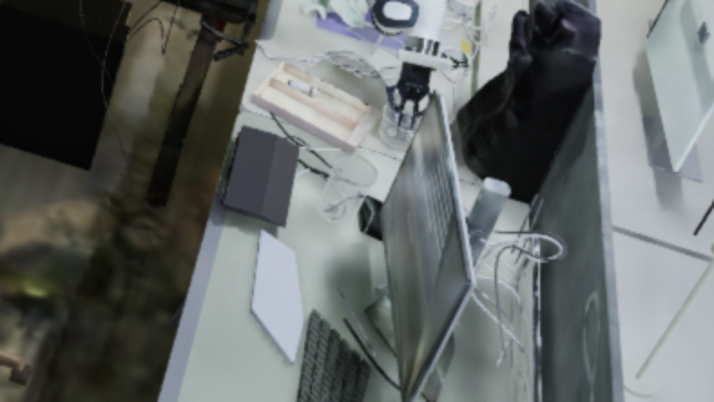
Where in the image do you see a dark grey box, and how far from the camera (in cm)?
(261, 189), 336.9 cm

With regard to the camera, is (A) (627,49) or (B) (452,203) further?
(A) (627,49)

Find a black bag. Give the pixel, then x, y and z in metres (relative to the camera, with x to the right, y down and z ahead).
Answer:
(513,116), at (0.381, -0.205, 3.634)

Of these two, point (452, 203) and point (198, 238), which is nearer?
point (452, 203)

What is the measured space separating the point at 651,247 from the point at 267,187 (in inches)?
40.83

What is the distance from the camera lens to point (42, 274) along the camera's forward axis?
404.5 centimetres

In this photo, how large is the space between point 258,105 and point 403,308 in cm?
85.3

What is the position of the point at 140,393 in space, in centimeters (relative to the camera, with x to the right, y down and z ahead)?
(-55.5, 49.5, 384.0)

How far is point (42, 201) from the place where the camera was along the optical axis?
4.259 m

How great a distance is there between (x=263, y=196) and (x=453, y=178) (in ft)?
1.904

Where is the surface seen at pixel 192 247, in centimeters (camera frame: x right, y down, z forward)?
(-47.4, 13.4, 432.0)

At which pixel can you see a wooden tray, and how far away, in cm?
(341, 116), 373.5 cm

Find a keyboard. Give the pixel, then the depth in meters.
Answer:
[334,361], 3.074 meters

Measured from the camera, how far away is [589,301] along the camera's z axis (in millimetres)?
3006

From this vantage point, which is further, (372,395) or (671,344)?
(671,344)

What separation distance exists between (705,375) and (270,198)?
42.65 inches

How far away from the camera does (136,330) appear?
13.131 ft

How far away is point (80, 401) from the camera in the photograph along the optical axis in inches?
147.98

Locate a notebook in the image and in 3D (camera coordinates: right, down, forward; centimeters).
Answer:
(287, 323), at (-14.6, 25.5, 312.8)

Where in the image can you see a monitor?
(423, 326)

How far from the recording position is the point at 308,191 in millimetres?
3507

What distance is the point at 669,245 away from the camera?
3.823 meters

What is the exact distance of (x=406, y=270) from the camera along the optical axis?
3086 mm
